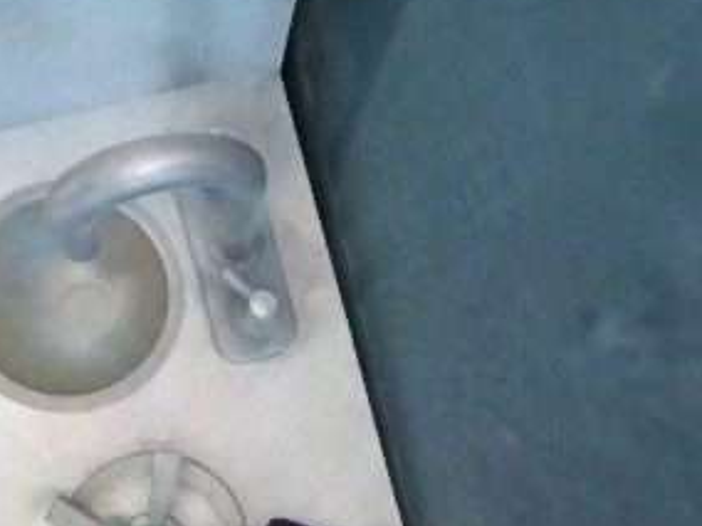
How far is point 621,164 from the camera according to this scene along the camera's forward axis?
0.143 m

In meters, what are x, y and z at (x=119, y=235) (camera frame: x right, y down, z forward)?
(-0.183, -0.016, 0.327)

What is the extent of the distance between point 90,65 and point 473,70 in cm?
22.4

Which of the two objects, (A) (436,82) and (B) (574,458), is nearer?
(B) (574,458)

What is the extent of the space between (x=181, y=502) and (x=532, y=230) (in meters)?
0.253

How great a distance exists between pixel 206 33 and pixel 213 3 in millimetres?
22

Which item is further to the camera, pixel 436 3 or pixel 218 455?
pixel 218 455

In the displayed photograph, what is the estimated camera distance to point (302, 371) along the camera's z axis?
31.5 centimetres

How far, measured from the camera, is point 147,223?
307 mm

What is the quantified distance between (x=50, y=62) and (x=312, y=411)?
27.3cm

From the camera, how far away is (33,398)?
25.2cm

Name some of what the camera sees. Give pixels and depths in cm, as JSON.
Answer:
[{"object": "faucet spout", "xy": [124, 176], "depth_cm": 15.4}, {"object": "tap handle", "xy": [265, 314], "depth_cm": 25.8}]

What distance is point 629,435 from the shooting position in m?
0.147

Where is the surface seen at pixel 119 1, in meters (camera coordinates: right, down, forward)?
(-0.129, -0.132, 0.251)

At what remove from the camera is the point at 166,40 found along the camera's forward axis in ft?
0.957

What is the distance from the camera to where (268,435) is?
296 mm

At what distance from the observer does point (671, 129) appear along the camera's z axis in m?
0.132

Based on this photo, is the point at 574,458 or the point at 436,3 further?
the point at 436,3
